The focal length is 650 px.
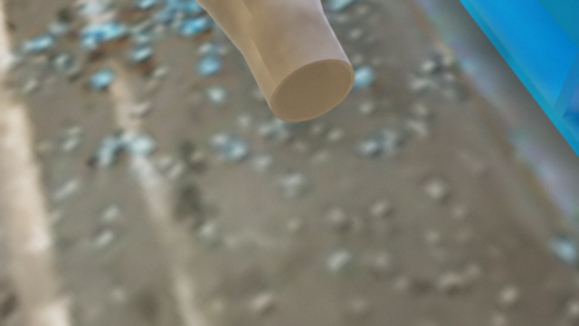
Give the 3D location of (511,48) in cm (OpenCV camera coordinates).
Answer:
(5.6, -2.9, 16.4)

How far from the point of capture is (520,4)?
172 millimetres

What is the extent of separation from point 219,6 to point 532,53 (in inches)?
3.13

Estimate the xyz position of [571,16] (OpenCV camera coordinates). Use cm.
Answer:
(7.0, -3.6, 16.1)

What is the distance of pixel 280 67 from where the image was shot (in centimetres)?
14.9

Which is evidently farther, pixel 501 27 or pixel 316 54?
pixel 501 27

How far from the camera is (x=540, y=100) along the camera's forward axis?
0.158 metres

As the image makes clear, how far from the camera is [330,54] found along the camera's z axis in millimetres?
149

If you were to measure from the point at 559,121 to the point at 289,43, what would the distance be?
0.066 metres

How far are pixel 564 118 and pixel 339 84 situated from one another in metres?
0.054

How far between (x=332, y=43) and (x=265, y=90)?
0.063ft

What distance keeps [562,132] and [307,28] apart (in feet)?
0.213

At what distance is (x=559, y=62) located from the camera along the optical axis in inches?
6.34

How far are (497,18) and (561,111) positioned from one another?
33 millimetres

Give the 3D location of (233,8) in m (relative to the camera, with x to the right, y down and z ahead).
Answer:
(-0.014, -0.038, 0.161)

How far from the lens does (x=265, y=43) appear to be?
15.3 centimetres

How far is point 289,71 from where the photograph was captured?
14.8 cm

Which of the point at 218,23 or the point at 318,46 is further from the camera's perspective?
the point at 218,23

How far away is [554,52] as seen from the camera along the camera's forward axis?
163mm

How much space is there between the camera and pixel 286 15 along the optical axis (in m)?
0.154
